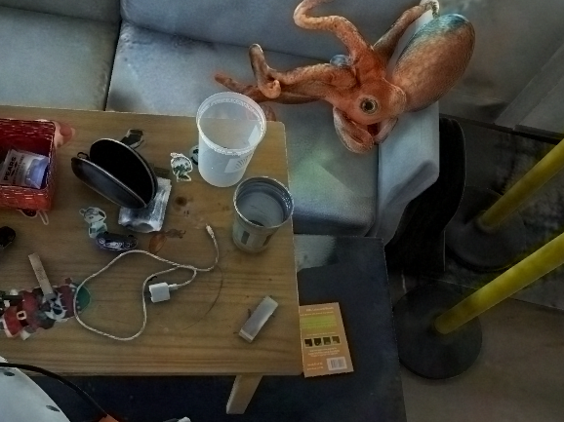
Q: What's the physical length of the translucent plastic container?
A: 16.2 cm.
Q: Which sits further from the lens, the barrier post located at x=421, y=318 or the red basket located at x=19, y=130?
A: The barrier post.
Q: How broad is the translucent plastic container?
A: 10.7 cm.
